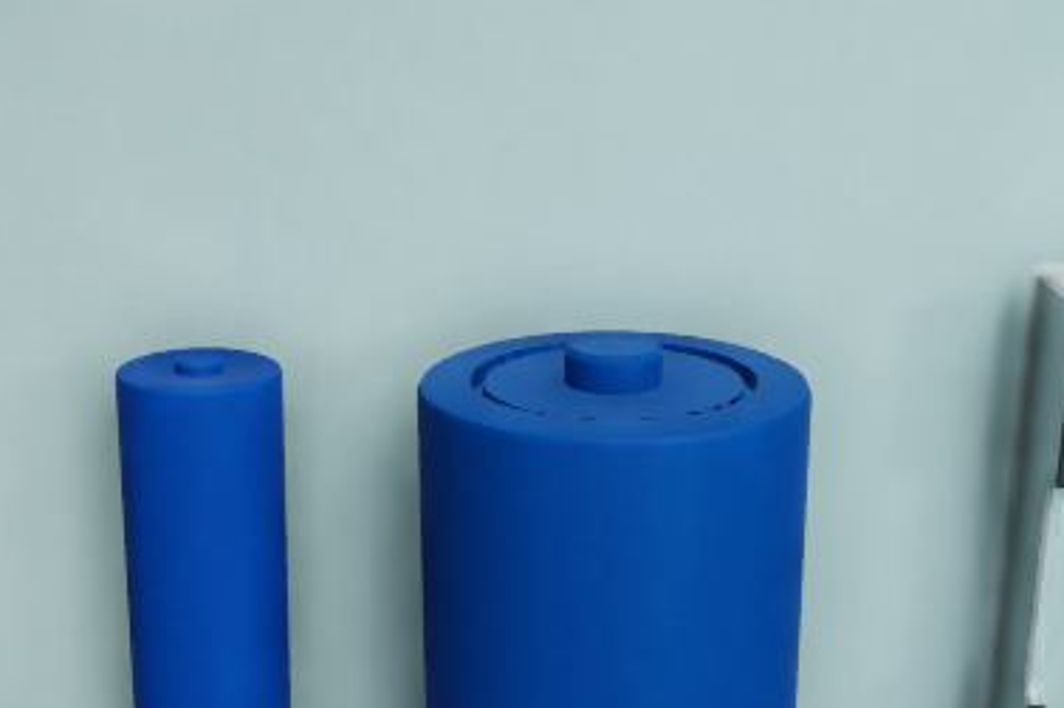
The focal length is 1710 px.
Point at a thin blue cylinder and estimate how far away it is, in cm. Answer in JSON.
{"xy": [204, 526], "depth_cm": 15.0}
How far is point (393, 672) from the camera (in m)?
0.17
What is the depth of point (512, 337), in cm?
15.9
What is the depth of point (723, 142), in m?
0.15
